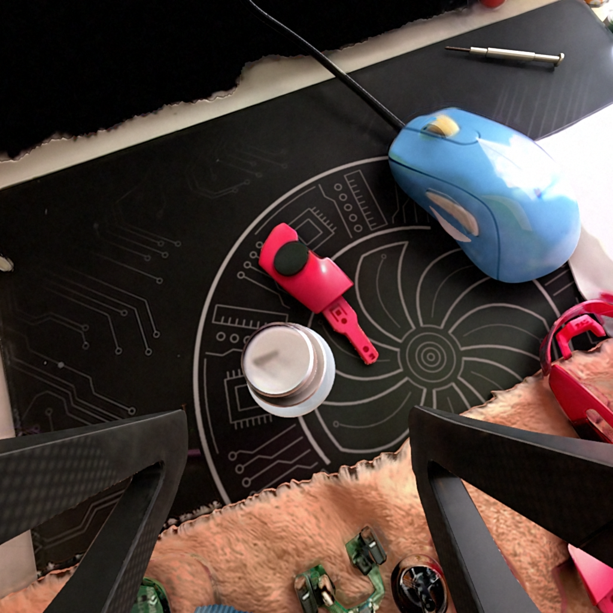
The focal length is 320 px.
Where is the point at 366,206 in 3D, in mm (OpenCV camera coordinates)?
(36, -60, 191)

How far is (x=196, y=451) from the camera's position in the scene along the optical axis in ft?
0.518

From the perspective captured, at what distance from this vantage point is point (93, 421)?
0.162 metres

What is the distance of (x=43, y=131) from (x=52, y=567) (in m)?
0.249

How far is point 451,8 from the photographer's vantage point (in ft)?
0.770

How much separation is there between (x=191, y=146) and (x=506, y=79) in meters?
0.215

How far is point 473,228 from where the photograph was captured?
0.162 m

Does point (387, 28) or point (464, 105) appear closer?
point (464, 105)

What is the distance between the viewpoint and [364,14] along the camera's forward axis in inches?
8.82

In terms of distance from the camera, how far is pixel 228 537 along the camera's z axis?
0.147 m

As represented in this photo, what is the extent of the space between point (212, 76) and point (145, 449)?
243 mm

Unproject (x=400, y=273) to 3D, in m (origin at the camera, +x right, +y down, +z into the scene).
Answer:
(0.054, -0.019, 0.181)

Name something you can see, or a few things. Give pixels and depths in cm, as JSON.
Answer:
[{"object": "small silver screwdriver", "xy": [525, 55], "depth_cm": 21.2}, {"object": "black mouse cable", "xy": [388, 118], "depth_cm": 19.2}, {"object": "small green circuit board", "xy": [314, 592], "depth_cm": 13.5}, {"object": "pink mouse shell", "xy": [579, 395], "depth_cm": 14.6}, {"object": "pink button cover", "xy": [301, 276], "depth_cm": 16.8}, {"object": "blue mouse", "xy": [491, 190], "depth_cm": 15.2}]

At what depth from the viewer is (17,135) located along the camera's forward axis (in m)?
0.206

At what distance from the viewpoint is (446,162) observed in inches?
6.43

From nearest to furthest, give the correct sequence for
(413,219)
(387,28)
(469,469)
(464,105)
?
(469,469)
(413,219)
(464,105)
(387,28)

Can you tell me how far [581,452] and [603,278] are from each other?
197mm
